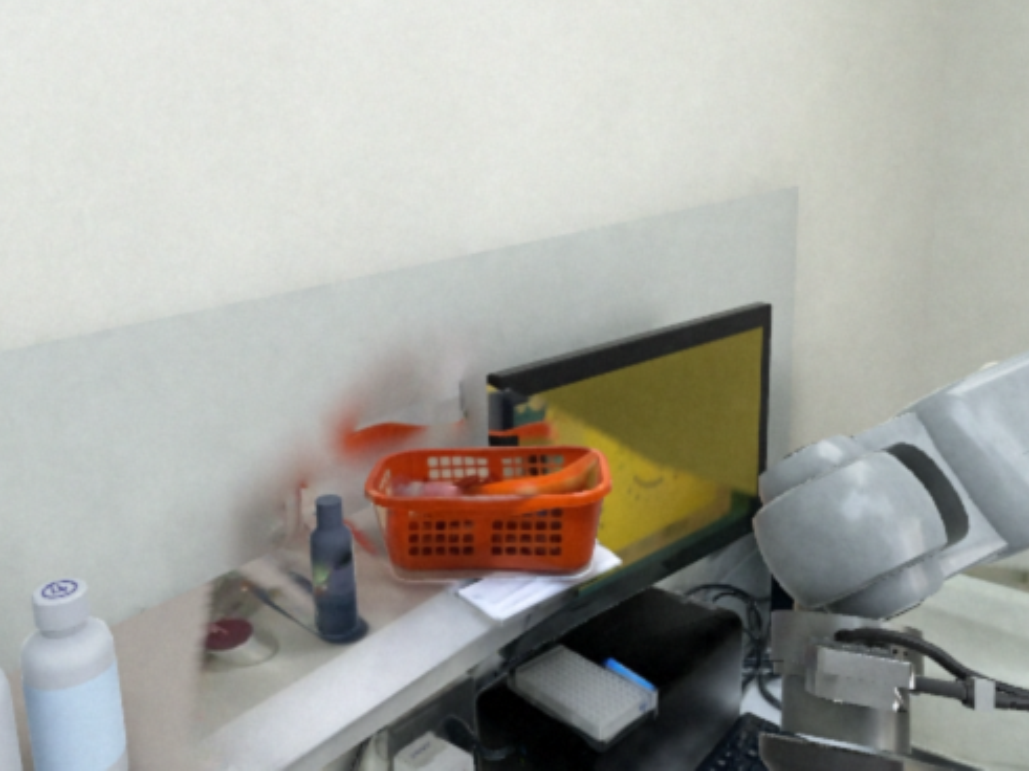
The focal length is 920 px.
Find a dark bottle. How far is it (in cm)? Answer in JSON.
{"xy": [336, 623], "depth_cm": 61.9}
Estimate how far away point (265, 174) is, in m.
0.745
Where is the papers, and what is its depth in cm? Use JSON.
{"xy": [535, 593], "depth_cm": 65.7}
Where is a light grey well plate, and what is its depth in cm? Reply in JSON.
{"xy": [596, 694], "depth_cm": 91.1}
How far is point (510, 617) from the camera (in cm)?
62.9
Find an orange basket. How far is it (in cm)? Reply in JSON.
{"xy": [531, 501], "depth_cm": 64.5}
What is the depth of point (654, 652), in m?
1.015
